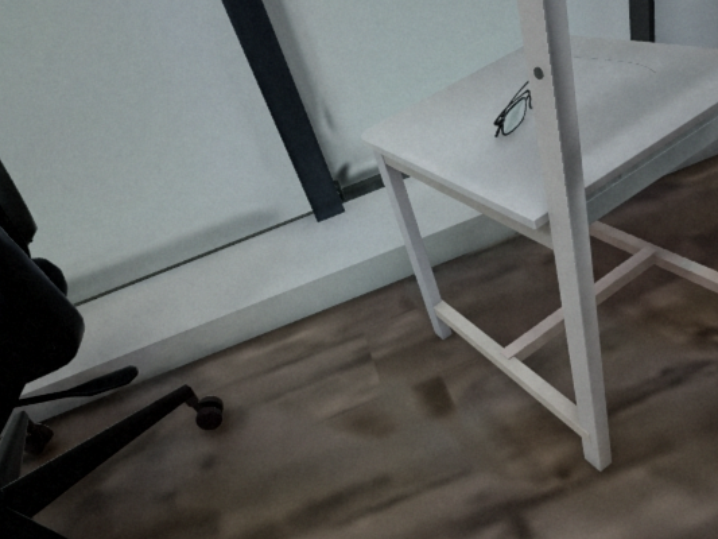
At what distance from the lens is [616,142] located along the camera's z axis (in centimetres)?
59.5

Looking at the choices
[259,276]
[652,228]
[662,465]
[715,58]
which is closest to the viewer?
[715,58]

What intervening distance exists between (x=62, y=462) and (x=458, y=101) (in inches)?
33.15

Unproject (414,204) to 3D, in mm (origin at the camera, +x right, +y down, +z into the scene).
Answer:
(138, -161, 1356)

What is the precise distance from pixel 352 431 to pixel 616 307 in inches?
20.72

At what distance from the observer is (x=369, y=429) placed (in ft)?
3.133

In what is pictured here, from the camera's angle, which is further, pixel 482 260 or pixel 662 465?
pixel 482 260

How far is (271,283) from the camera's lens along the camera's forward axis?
1.275m

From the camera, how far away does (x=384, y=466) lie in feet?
2.901

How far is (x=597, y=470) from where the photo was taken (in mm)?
761

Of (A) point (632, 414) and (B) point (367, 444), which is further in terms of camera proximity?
(B) point (367, 444)

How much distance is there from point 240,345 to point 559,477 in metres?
0.754

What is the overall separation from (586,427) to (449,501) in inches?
8.96

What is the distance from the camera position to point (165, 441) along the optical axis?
1.100 m

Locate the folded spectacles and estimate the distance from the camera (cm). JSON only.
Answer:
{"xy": [519, 113], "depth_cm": 69.0}

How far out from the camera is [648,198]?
1.209 m

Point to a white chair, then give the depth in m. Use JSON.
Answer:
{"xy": [562, 163], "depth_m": 0.477}

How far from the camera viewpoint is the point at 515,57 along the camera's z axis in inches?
35.26

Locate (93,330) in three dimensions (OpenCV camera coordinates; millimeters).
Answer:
(-638, 148, 1366)
